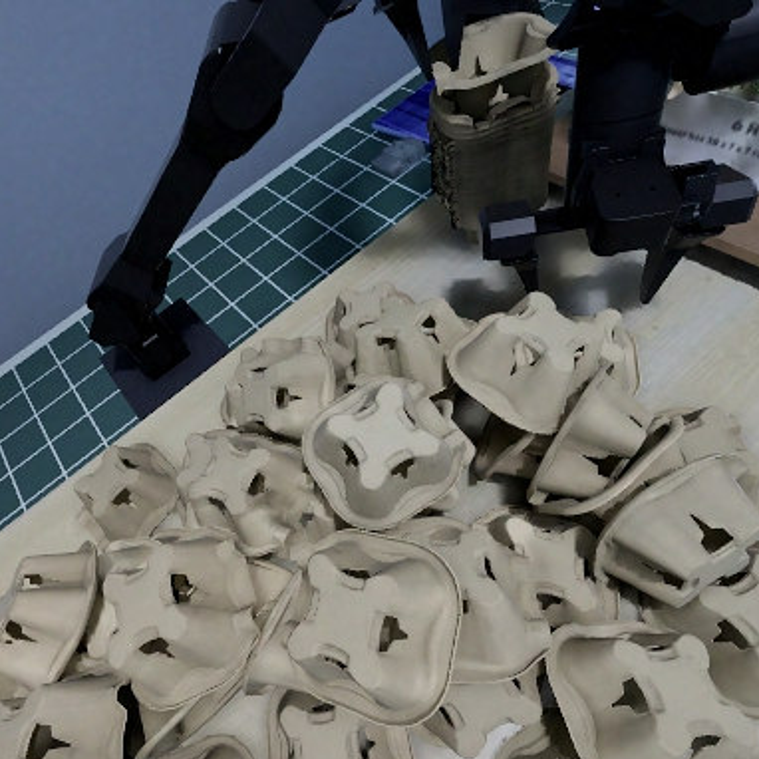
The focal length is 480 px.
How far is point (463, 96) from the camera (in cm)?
43.6
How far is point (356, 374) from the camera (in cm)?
42.5
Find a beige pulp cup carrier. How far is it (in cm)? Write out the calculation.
Location: (555, 396)
Endpoints: (489, 411), (556, 309)
Span in pixels = √((556 − 489)² + (411 − 309)²) = 122 px
Real span ≈ 8.7 cm
Distance = focal length × real span / span in pixels = 480 × 8.7 / 122 = 34.2 cm
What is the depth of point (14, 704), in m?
0.306
